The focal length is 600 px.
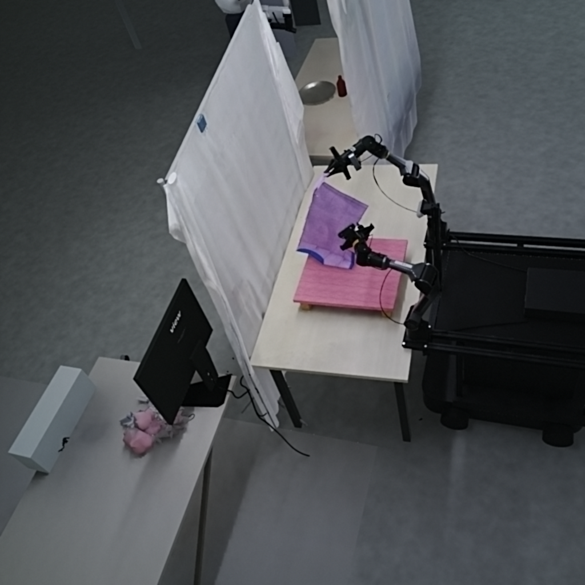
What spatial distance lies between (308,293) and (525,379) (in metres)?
1.095

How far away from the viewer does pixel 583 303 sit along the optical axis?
2485 millimetres

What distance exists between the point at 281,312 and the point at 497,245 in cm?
107.7

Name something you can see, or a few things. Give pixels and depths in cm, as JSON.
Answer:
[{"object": "polo shirt", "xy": [321, 214], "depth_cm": 267.7}]

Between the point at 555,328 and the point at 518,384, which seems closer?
the point at 555,328

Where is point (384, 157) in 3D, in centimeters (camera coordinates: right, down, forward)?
(40.3, -59.1, 261.0)

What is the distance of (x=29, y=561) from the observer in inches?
92.50

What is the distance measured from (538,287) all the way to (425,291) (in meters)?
0.651

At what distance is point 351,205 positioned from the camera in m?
2.619

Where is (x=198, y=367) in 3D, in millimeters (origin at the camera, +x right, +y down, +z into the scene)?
(-399, 319, 2532)

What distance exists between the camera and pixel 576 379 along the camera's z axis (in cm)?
268.9

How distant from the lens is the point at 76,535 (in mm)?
2379

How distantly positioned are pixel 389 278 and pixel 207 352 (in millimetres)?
896

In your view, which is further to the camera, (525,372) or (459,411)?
(459,411)

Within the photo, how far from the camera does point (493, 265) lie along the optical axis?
2.796 meters

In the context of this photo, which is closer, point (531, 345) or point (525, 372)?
point (531, 345)

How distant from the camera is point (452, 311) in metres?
2.680

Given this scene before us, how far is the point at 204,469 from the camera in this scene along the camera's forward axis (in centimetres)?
267.5
